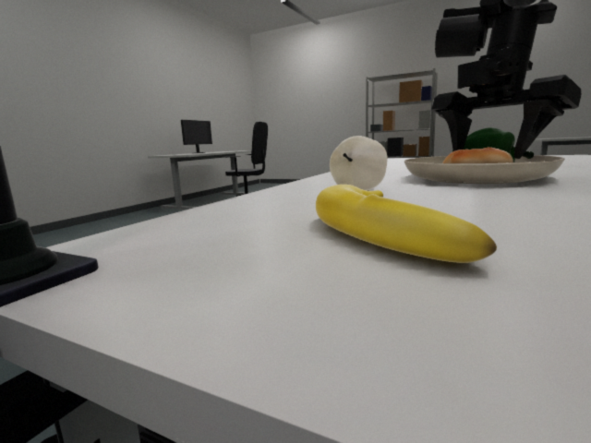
Query: What's the camera's distance to the yellow banana near 354,205?
Result: 22.4 cm
Query: I want to know how far the white pear near 363,172 is from the camera.
Result: 40.5 cm
Query: The black pole mount near 25,261 closer than 30 cm to the lens?
Result: yes
Query: Seen from the camera, which is farther off, the beige round plate near 439,170 or the spot at pixel 324,318?
Result: the beige round plate near 439,170
Query: Depth to the spot at pixel 535,127, please.
Result: 46.1 cm
Query: Give me the range from the camera to the spot at pixel 79,356.
Result: 12.6 cm
Query: Which one is more distant from the lens: the spot at pixel 492,235 or the spot at pixel 343,275?
Result: the spot at pixel 492,235
Query: If I'm looking through this camera, how far away is the spot at pixel 291,394?
Result: 9.5 cm
